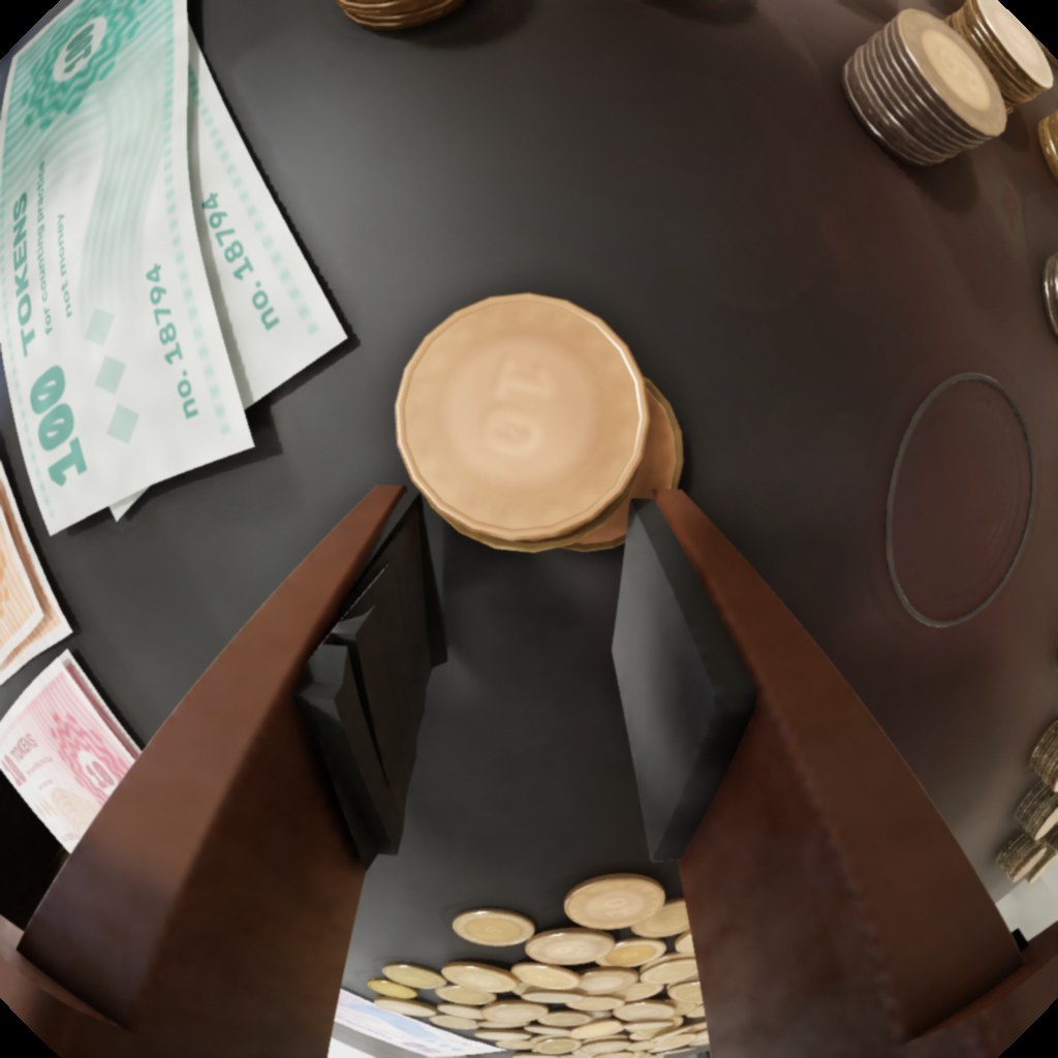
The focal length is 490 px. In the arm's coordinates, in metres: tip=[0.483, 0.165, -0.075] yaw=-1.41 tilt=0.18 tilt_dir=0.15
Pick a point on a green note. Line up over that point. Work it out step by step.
Green note: at (88, 419)
Where the gripper would land: (528, 550)
Gap right in the picture ~ -0.088 m
Gap up in the picture ~ 0.026 m
Picture right, in the arm's axes = (cos(yaw), sin(yaw)) = (cos(-1.41), sin(-1.41)) = (0.160, -0.987)
Picture up, in the arm's axes = (-sin(yaw), cos(yaw)) = (0.987, 0.160)
Move = gap right * picture right + gap up * picture up = -0.088 * (0.160, -0.987) + 0.026 * (0.987, 0.160) = (0.012, 0.091) m
Target = tip + move = (0.483, 0.165) + (0.012, 0.091) = (0.495, 0.256) m
Distance to move = sqrt(0.012**2 + 0.091**2) = 0.092 m
Lined up before moving (within 0.02 m)? 0.092 >= 0.02, so no
